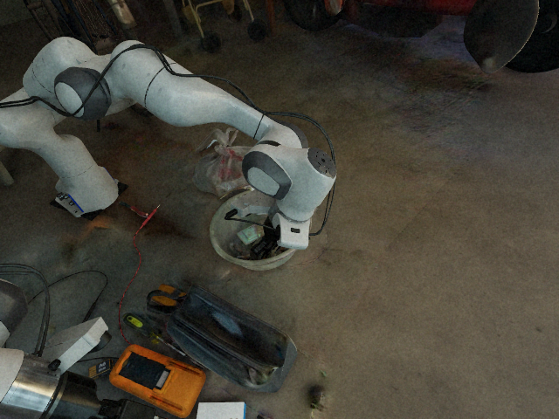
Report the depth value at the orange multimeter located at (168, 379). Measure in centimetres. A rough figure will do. Maybe 63 cm.
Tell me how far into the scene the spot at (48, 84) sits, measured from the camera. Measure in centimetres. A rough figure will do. About 68 cm from the camera.
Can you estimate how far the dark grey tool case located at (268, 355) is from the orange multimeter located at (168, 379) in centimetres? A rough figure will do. Around 22 cm.
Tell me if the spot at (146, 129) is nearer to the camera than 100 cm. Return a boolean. false
